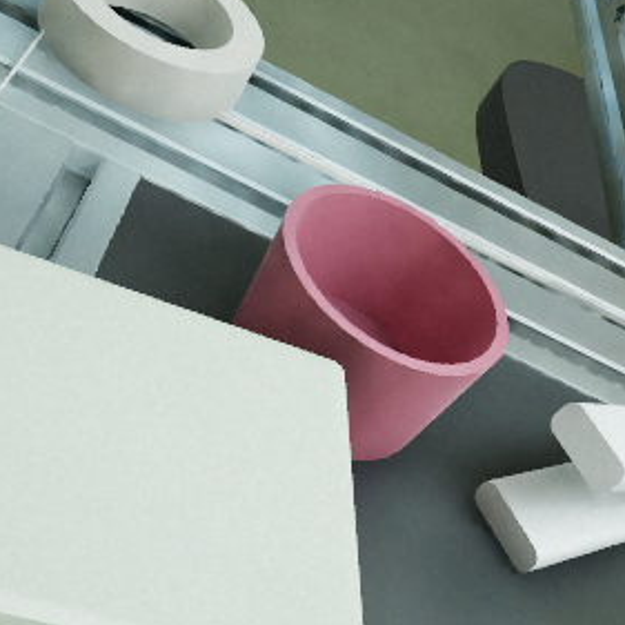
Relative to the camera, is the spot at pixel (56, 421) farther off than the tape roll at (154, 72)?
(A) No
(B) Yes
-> A
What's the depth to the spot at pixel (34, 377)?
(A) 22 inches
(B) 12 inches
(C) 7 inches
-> C
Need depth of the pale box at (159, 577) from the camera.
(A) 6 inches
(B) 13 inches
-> A
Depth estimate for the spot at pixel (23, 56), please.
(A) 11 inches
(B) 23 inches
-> A
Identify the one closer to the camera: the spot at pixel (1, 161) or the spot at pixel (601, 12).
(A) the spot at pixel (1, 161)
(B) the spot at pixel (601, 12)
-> A
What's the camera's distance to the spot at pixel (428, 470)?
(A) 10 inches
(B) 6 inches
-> A
